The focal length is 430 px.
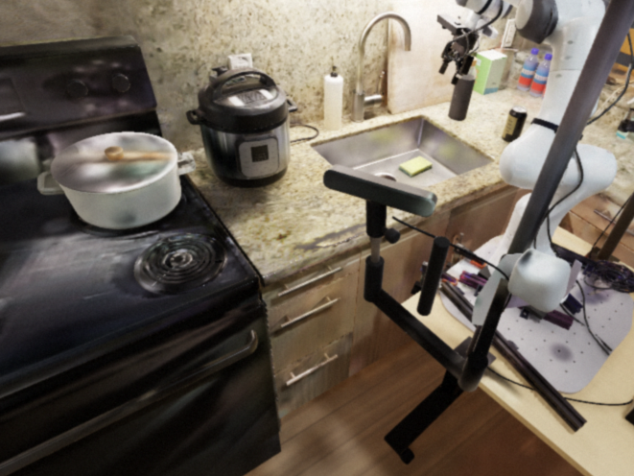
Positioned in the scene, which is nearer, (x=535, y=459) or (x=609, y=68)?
(x=609, y=68)

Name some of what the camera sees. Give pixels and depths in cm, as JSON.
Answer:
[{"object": "stove door", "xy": [50, 467], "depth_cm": 92.0}, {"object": "pot", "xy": [136, 213], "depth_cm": 100.4}]

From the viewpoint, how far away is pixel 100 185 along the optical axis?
954 mm

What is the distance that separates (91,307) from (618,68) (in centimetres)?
214.4

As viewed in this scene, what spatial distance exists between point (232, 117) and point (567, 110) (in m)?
0.786

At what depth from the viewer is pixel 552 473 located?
143.2 centimetres

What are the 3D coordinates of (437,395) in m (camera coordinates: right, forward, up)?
(0.473, 1.587, -0.614)

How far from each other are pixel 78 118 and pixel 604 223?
1.587m

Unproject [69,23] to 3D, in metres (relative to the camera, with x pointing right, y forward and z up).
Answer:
(-0.550, 1.103, 0.485)

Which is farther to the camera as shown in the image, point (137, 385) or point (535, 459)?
point (535, 459)

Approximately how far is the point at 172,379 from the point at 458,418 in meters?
1.158

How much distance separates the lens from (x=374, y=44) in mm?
1533

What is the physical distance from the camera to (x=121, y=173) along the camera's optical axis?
0.986 metres

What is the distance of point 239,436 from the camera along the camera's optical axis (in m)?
1.256

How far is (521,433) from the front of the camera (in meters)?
1.549

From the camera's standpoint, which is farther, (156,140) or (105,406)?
(156,140)

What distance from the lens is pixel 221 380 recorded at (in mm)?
1052

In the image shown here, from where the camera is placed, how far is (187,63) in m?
1.274
